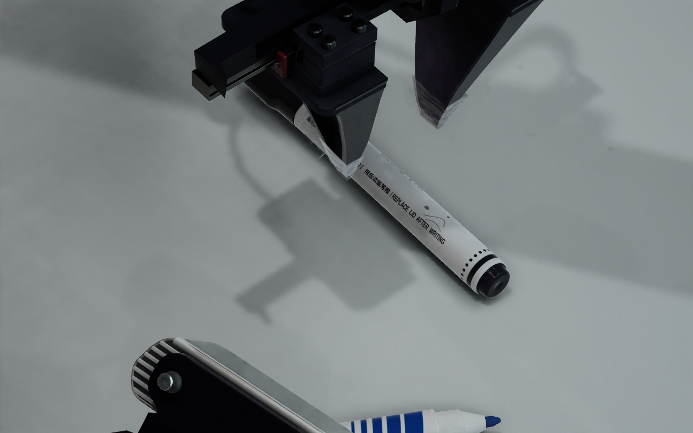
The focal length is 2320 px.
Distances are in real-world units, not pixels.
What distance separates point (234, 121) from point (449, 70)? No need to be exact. ~4 inches
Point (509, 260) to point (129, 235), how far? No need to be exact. Around 6 inches, point to point.
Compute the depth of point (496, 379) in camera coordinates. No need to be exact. 33 inches from the camera.
